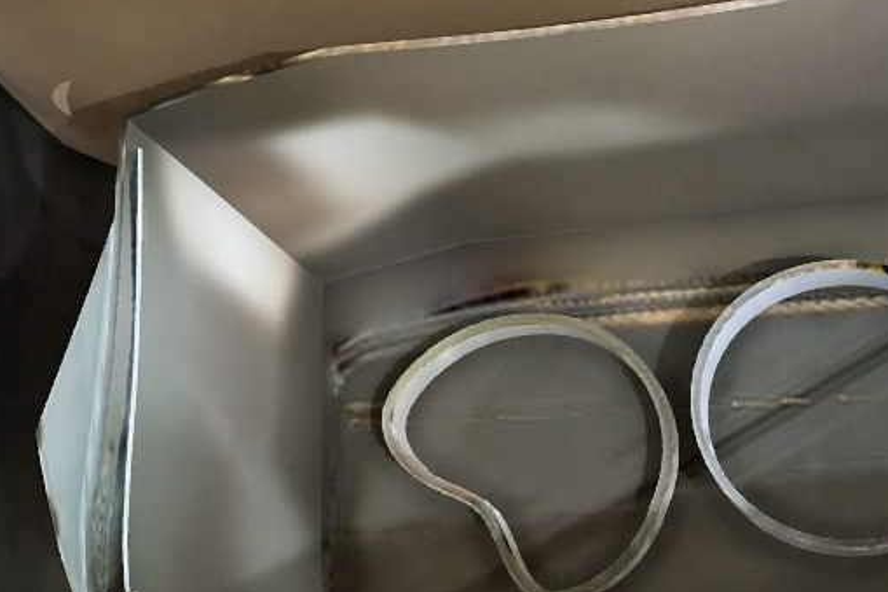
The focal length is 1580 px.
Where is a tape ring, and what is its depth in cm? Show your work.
Location: (803, 276)
Opposite edges: (847, 260), (847, 557)
Apparent span = 557 - 260 = 297 px
Real span ≈ 8.3 cm
Depth = focal length * real span / apparent span = 1580 * 8.3 / 297 = 44.2 cm
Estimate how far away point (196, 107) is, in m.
0.370
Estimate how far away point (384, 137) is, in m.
0.402
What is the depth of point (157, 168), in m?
0.383
